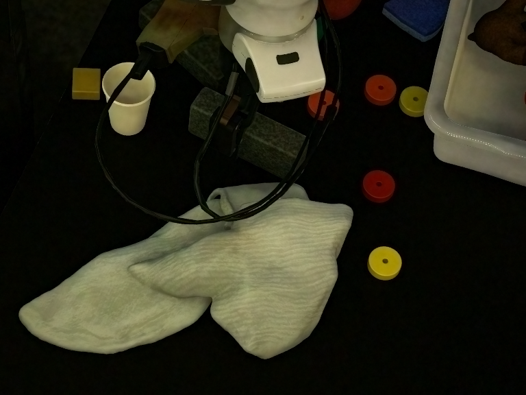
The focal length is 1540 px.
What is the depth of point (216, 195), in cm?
161.2
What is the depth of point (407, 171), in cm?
167.4
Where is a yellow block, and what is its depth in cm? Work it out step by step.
Position in the image: (84, 81)
Opposite edges: (85, 99), (86, 68)
Size in pixels = sqrt((86 - 85)^2 + (99 - 68)^2) = 31 px
Actual size: about 3.5 cm
Depth = focal length * actual size / size in pixels = 1540 * 3.5 / 31 = 173.9 cm
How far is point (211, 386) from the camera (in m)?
1.527
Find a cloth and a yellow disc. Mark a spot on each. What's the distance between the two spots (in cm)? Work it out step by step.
Cloth: at (276, 270), depth: about 153.2 cm
Yellow disc: at (385, 267), depth: about 159.9 cm
Gap in the image plane: about 11.4 cm
Depth gap = 159.9 - 153.2 = 6.7 cm
Distance = sqrt(gap in the image plane^2 + depth gap^2) = sqrt(11.4^2 + 6.7^2) = 13.2 cm
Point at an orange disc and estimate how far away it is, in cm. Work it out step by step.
Position in the image: (386, 91)
Opposite edges: (365, 86), (395, 93)
Size in pixels = sqrt((395 - 365)^2 + (93 - 86)^2) = 31 px
Actual size: about 3.5 cm
Depth = focal length * actual size / size in pixels = 1540 * 3.5 / 31 = 173.9 cm
